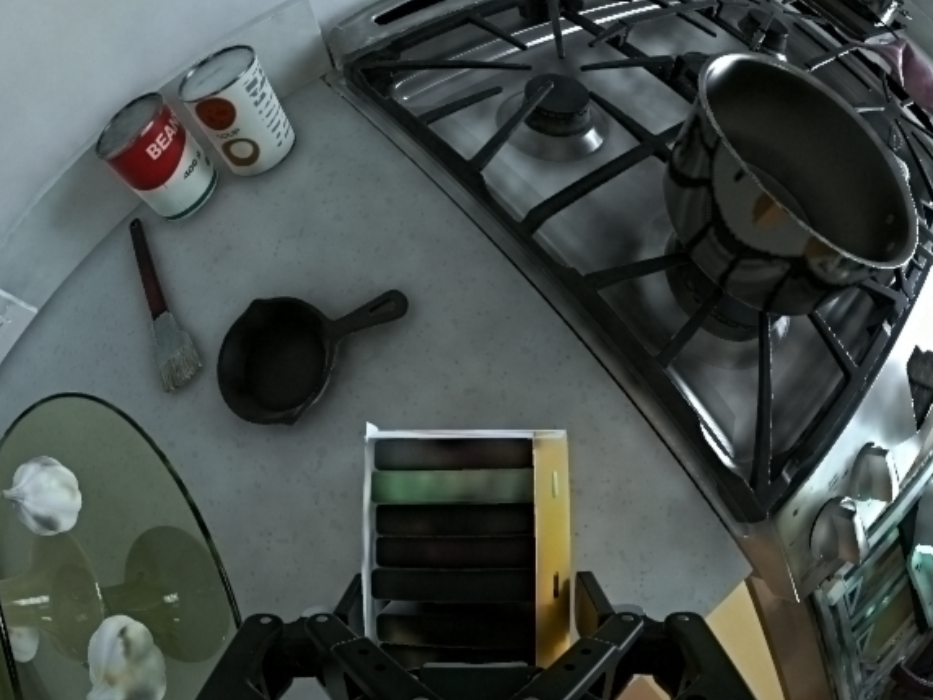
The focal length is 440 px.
Query: how far left-right is the food can at (x=233, y=96) relative to the hand
I need it in cm. Format: JSON Positive means left.
Result: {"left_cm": 18.9}
Query: How would you describe where the steel pot at (x=813, y=227) is, relative to the fingers, on all three gripper axes (cm)? Format: JSON Count left and down and forward as positive.
Result: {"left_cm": -27.8, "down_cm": -21.4, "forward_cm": 9.4}
Query: How far does the food can at (x=233, y=96) lie from the point of view of this shot (cm)? Format: JSON
Result: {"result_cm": 26.3}
Query: Compared with the jaws, is the small black pan at (x=279, y=386) on the left or the right? Format: JSON
Result: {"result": "left"}
Query: How far must the end effector travel sideways and vertically to aim directly at point (x=372, y=373) (cm)? Format: JSON Count left and down as positive.
Result: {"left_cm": 7.0, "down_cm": -9.0}
Query: How far away along the pointing direction is the small black pan at (x=279, y=386) from the gripper fingertips (cm)? Format: JSON
Result: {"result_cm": 12.4}
Query: In the gripper's own frame, what is the left/right and up/down move toward point (x=438, y=168) (cm)? Format: JSON Positive means left and down.
Result: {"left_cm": 2.7, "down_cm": -26.2}
Query: up or down, end-effector frame, gripper line to the small black pan at (x=279, y=386), how far
I need it in cm. Format: JSON Positive means down.
Result: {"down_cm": -8.2}
